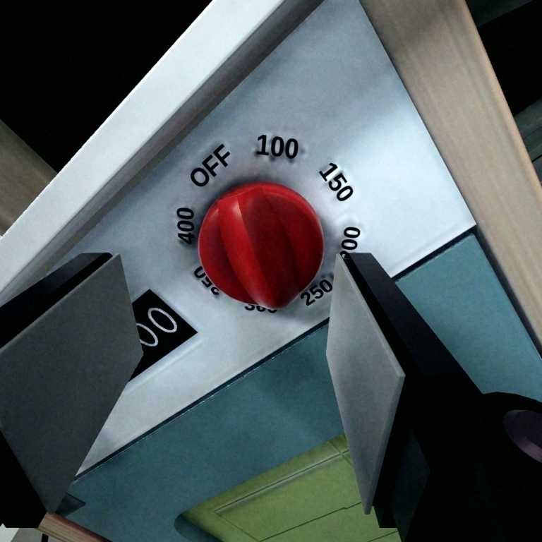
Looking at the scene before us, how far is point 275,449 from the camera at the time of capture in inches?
5.60

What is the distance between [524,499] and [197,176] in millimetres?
90

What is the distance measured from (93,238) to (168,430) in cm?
9.2

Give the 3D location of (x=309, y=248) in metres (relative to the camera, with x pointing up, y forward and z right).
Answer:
(0.007, 0.088, 0.011)

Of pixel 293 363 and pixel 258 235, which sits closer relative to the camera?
pixel 258 235

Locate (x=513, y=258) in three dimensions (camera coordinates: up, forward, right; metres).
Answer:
(0.004, 0.098, 0.079)

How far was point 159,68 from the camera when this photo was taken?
2.48 inches

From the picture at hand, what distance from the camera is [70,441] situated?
5.2cm

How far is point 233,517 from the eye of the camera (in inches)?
7.23

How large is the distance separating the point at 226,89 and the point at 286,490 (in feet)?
0.648

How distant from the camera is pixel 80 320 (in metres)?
0.055

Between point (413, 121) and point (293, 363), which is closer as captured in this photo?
point (413, 121)

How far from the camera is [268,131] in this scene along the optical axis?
0.083 metres

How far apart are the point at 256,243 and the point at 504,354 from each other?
0.109 metres

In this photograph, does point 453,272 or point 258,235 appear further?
point 453,272

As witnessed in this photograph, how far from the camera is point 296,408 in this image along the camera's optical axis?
5.13 inches

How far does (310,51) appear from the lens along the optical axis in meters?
0.076
